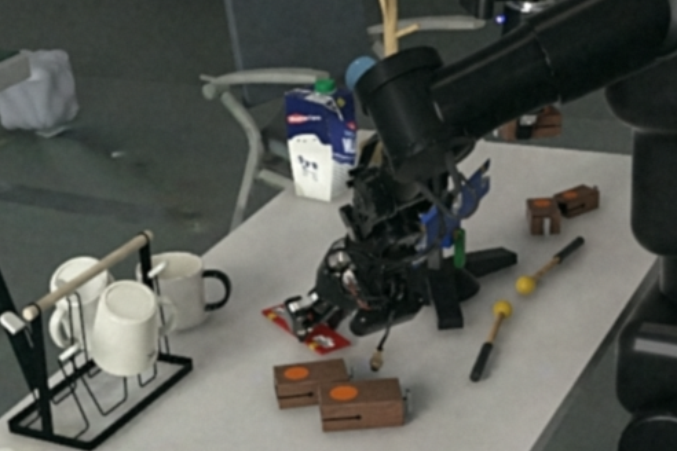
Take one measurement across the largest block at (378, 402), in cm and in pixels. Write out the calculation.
True size ≈ 10.8 cm
Endpoints: (319, 408), (411, 400)
Apparent size = √((411 - 319)² + (408 - 400)²) = 92 px
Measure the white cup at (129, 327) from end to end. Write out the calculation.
True size ≈ 11.1 cm
Endpoints: (108, 372), (149, 287)
Apparent size = √((149 - 108)² + (372 - 287)²) = 94 px
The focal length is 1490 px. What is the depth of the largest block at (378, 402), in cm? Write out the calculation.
Distance = focal length · true size / apparent size = 1490 · 10.8 / 92 = 174.9 cm
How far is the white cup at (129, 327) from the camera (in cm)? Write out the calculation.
Distance = focal length · true size / apparent size = 1490 · 11.1 / 94 = 175.9 cm
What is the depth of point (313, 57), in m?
3.590
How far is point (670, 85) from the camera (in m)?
1.503
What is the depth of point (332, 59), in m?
3.629
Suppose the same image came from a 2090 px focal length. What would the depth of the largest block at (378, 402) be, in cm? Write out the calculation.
Distance = focal length · true size / apparent size = 2090 · 10.8 / 92 = 245.3 cm
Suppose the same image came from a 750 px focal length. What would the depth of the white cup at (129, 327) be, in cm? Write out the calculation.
Distance = focal length · true size / apparent size = 750 · 11.1 / 94 = 88.6 cm
